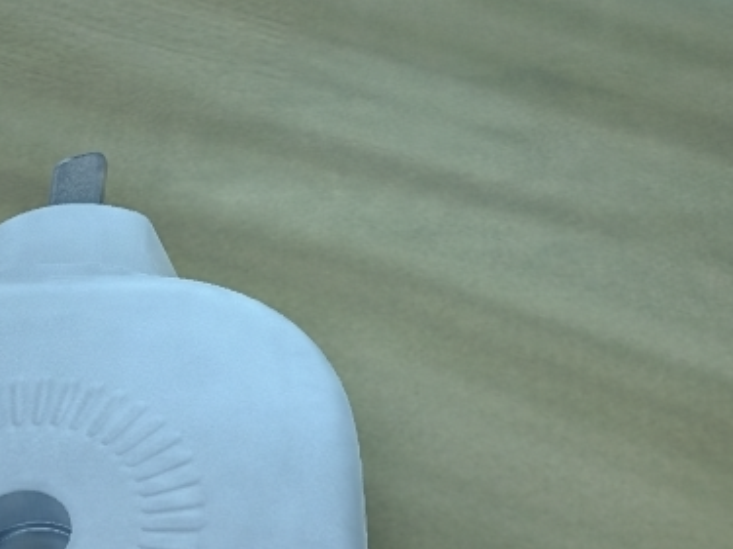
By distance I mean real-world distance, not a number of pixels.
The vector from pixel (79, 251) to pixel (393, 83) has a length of 87 millimeters.
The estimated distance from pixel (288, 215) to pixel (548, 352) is 41 millimeters.
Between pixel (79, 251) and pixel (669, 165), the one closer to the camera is pixel (79, 251).
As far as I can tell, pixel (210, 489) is 118 millimeters from the camera.
